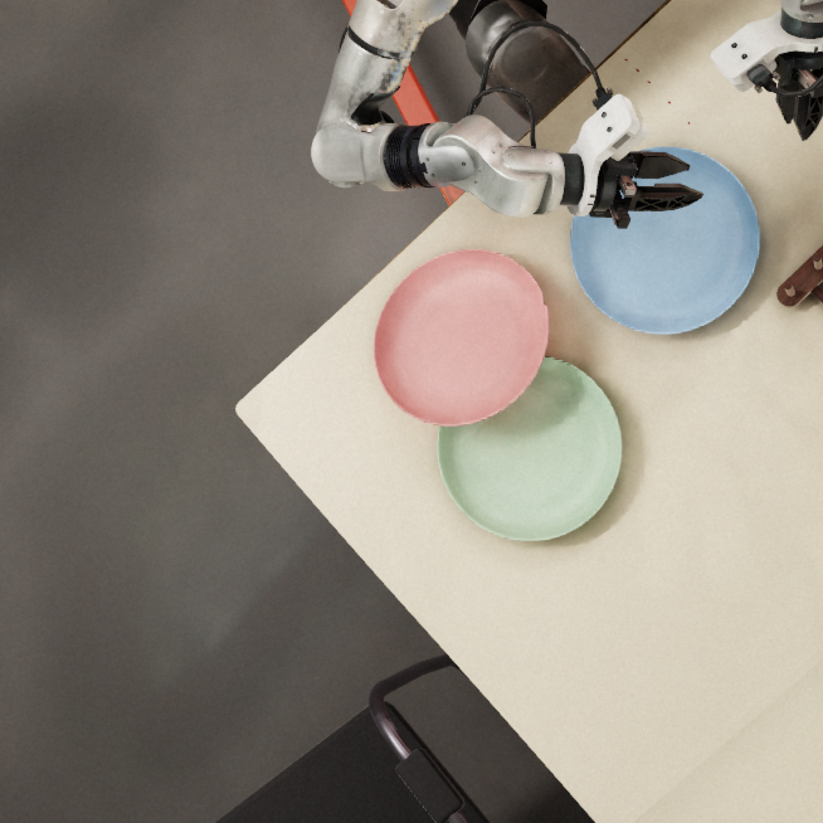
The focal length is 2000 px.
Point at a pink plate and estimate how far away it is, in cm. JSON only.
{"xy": [462, 313], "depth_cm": 209.9}
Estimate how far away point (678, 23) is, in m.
2.078
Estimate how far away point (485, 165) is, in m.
1.832
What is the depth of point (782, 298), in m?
2.015
